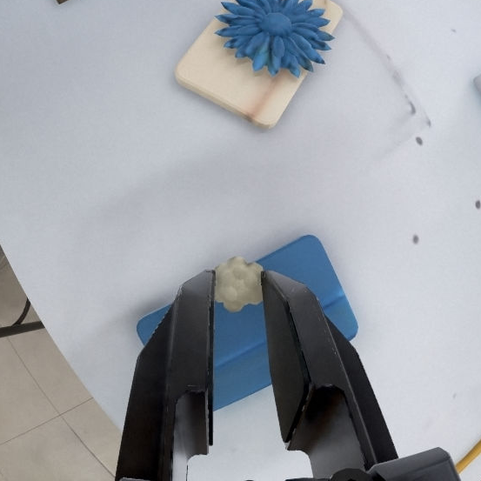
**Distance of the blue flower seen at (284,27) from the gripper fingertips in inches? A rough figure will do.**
About 5 in.

